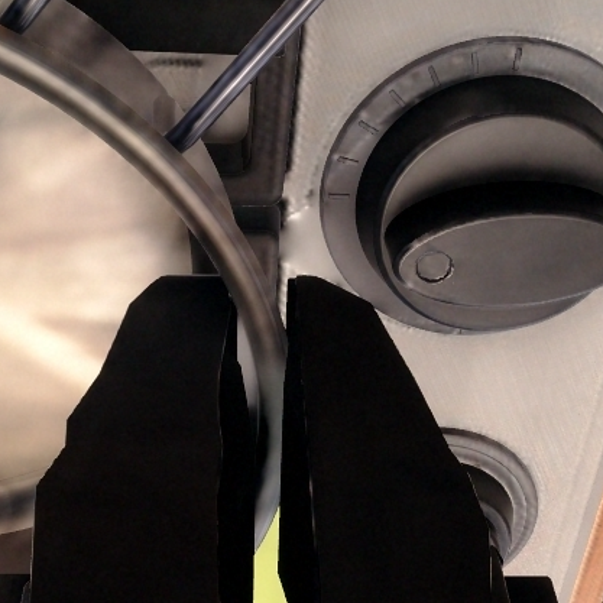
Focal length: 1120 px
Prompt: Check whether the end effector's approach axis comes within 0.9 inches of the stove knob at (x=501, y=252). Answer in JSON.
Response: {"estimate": false}

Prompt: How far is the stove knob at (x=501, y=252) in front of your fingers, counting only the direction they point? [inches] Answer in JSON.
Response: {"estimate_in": 2.2}

